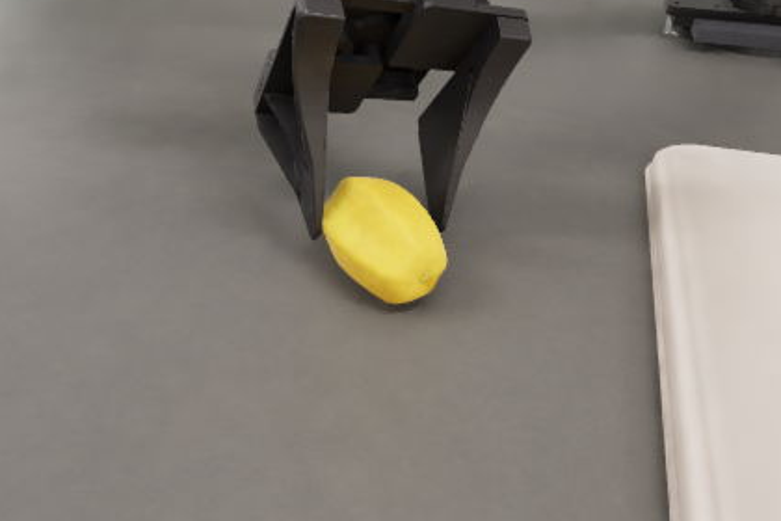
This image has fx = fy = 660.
| true width of the yellow fruit located at (367,250) (cm) | 5.3 |
| longest extent of the yellow fruit located at (367,250) (cm) | 7.6 |
